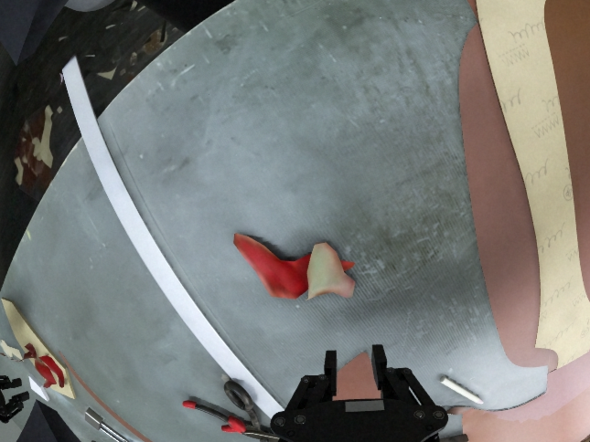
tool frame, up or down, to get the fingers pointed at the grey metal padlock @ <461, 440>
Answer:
Move down.
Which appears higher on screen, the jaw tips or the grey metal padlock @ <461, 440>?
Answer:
In the photo, the jaw tips appear higher than the grey metal padlock @ <461, 440>.
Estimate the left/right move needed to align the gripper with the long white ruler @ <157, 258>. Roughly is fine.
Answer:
7 in left, more or less.
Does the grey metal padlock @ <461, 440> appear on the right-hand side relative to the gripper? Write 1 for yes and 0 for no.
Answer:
1
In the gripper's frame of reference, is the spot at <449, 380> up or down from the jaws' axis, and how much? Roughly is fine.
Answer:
It's 4 in down.
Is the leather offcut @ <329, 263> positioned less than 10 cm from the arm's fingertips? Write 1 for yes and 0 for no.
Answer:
1
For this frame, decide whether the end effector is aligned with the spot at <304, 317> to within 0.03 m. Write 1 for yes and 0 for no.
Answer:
0
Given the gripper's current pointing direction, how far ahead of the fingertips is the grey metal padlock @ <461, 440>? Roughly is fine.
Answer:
Approx. 2 in.
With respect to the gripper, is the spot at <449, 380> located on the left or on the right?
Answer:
Right, I think.
